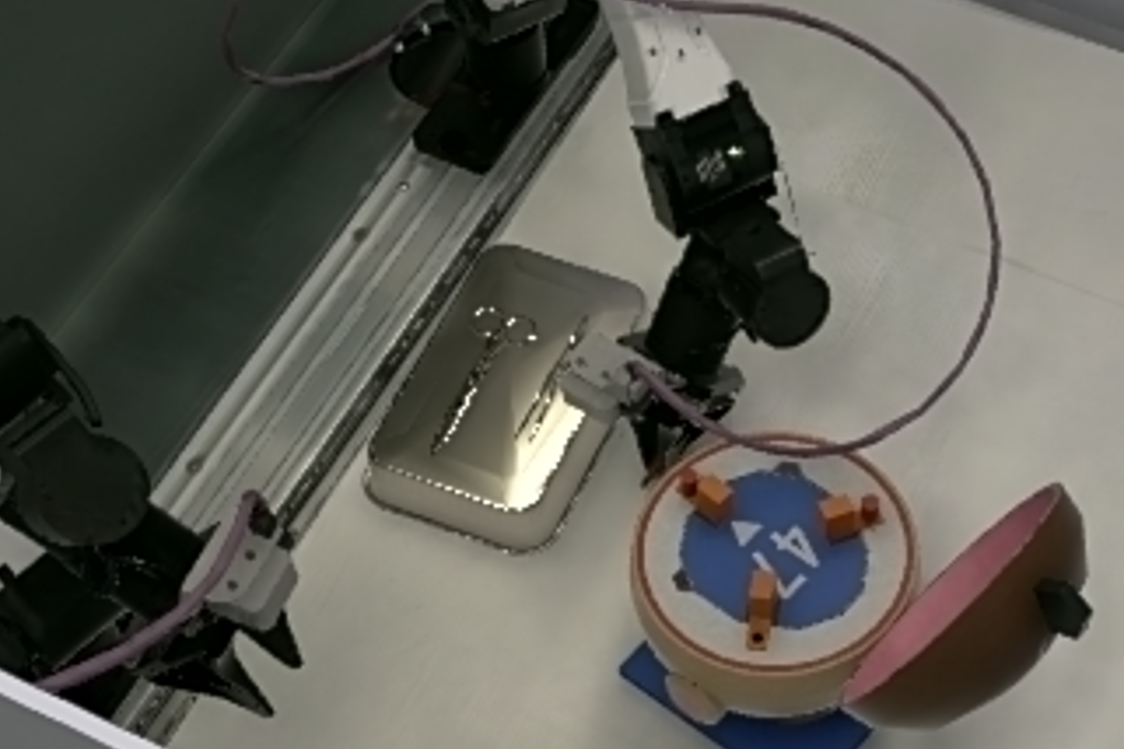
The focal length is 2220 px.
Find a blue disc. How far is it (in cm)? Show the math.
Position in the image: (758, 526)
Endpoints: (682, 537), (865, 563)
Size in the image = sqrt((865 - 682)**2 + (563 - 537)**2) = 185 px
True size ~ 12.0 cm
Distance from the camera = focal length * true size / size in the image = 2220 * 12.0 / 185 = 144.0 cm
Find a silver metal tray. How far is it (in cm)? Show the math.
Position in the image: (404, 477)
Endpoints: (443, 531), (576, 266)
Size in the image = sqrt((576 - 443)**2 + (531 - 266)**2) = 297 px
True size ~ 23.2 cm
Distance from the camera = focal length * true size / size in the image = 2220 * 23.2 / 297 = 173.4 cm
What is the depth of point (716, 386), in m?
1.550
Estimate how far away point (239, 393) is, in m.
1.692
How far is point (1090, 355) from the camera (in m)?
1.694
